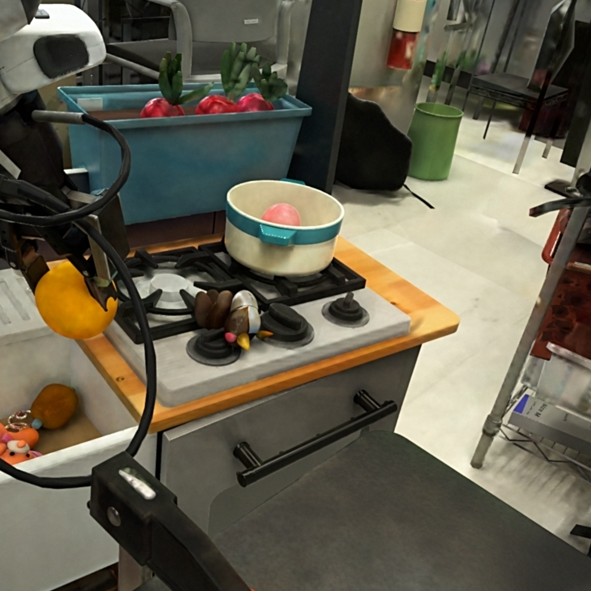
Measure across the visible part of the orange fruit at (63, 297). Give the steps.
Physical span ≈ 6.3 cm
Endpoints: (39, 279), (104, 329)
Span in pixels = √((104 − 39)² + (329 − 279)²) = 82 px
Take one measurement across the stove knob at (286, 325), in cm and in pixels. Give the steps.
Physical span ≈ 4.8 cm
Endpoints: (262, 314), (307, 336)
Span in pixels = √((307 − 262)² + (336 − 314)²) = 50 px
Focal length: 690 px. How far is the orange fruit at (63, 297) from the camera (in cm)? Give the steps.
Depth = focal length × physical span ÷ span in pixels = 690 × 6.3 ÷ 82 = 53.0 cm
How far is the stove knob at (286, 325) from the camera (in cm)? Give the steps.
Depth = focal length × physical span ÷ span in pixels = 690 × 4.8 ÷ 50 = 66.2 cm
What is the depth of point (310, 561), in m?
0.293
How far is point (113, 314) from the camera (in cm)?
55.2
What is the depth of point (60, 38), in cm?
40.5
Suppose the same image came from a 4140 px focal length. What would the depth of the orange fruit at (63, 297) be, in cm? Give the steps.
Depth = focal length × physical span ÷ span in pixels = 4140 × 6.3 ÷ 82 = 318.1 cm
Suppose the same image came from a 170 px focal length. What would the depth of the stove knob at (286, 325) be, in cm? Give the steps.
Depth = focal length × physical span ÷ span in pixels = 170 × 4.8 ÷ 50 = 16.3 cm
